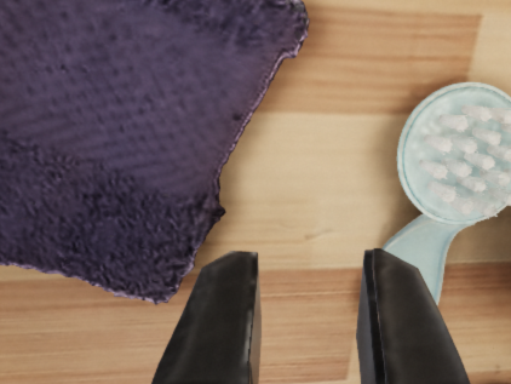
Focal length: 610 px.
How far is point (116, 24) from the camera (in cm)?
14.4
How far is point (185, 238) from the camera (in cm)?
18.1
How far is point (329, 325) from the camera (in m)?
0.225
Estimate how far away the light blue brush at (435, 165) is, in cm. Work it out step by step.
True size ≈ 3.3 cm
Edges: (400, 133), (491, 216)
Size in the image = √((491 - 400)² + (216 - 133)²) = 123 px
Depth = focal length · true size / size in the image = 610 · 3.3 / 123 = 16.4 cm
